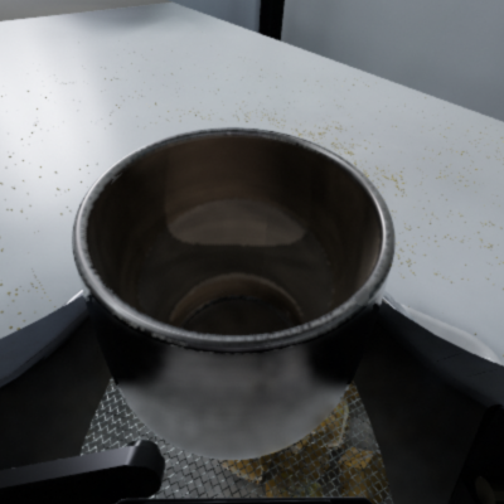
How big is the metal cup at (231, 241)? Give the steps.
Actual size ≈ 8.1 cm
Edge pixels: (195, 131), (298, 440)
Size in pixels = √((298 − 195)² + (440 − 131)²) = 326 px
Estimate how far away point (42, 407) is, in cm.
6.9
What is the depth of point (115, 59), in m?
0.570
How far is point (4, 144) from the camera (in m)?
0.368
